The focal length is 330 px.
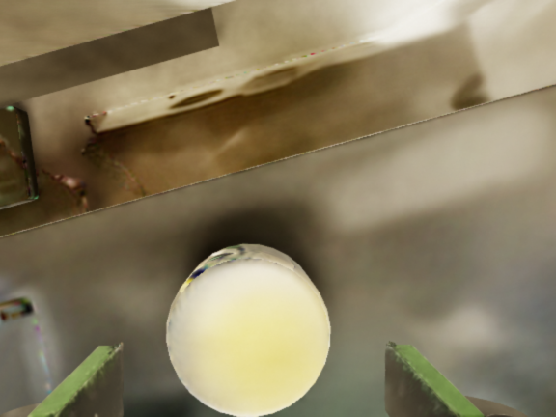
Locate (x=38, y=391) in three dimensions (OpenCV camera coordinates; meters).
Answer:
(-0.116, 0.089, 0.152)

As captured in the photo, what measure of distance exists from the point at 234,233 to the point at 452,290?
10.9cm

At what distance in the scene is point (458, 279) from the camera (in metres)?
0.167

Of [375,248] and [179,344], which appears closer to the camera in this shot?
[179,344]

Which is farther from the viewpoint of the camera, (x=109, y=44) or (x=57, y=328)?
(x=109, y=44)

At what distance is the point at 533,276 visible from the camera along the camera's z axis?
170mm

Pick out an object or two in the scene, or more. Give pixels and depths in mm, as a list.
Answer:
- pale yellow disc [224, 336]: 128 mm

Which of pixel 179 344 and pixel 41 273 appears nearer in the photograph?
pixel 179 344

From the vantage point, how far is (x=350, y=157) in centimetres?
16.0

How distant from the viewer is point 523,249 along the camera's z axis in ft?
0.554

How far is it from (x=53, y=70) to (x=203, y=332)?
87.7 centimetres

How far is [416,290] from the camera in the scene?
16.5 cm

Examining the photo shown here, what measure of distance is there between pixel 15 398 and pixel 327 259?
0.165m

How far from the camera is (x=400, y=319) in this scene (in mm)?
165

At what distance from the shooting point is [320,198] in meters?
0.160

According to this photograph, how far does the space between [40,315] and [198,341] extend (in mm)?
86

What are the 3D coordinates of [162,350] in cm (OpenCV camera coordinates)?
(-5.6, 6.9, 15.6)

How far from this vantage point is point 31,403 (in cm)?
15.2
